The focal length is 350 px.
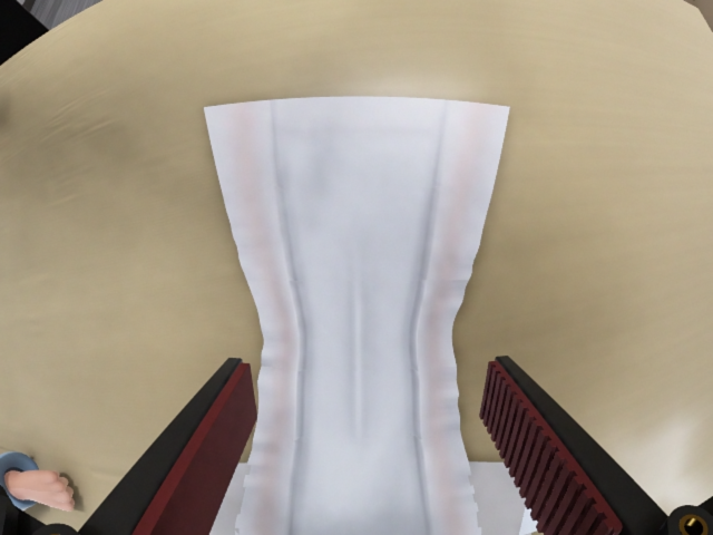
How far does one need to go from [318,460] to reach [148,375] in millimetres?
112

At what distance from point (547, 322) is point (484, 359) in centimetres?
4.5

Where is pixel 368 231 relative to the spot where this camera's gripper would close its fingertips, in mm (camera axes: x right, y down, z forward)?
(2, -57, 66)

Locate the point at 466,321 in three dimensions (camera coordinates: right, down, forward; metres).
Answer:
(0.059, 0.029, 0.180)

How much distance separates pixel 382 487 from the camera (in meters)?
0.167

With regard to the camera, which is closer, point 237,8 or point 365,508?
point 365,508

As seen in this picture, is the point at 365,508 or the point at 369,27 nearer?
the point at 365,508

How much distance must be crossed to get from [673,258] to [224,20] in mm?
373

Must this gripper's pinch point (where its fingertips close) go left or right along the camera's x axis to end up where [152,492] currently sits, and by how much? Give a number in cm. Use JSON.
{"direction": "left", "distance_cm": 4.1}

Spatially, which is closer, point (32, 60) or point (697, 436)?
point (697, 436)

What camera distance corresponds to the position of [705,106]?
0.638 feet

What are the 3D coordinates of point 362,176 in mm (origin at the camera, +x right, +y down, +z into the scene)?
(3, -48, 180)

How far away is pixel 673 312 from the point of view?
180 millimetres

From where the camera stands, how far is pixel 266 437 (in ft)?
0.559

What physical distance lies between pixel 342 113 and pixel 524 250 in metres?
0.130

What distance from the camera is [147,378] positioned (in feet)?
0.579

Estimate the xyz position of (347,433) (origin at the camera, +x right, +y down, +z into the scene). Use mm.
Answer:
(-5, 87, 169)

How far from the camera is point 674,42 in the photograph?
0.200 m

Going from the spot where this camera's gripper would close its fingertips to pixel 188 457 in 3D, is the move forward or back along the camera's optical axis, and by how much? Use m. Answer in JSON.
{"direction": "back", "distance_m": 0.055}

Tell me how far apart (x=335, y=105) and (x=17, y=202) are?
0.270 m

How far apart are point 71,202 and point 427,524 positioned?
1.031ft

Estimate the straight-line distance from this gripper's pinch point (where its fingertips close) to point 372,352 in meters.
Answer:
0.061

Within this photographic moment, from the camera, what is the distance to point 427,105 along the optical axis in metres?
0.185

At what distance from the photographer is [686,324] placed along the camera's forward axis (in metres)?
0.179

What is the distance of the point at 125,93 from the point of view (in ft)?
0.626
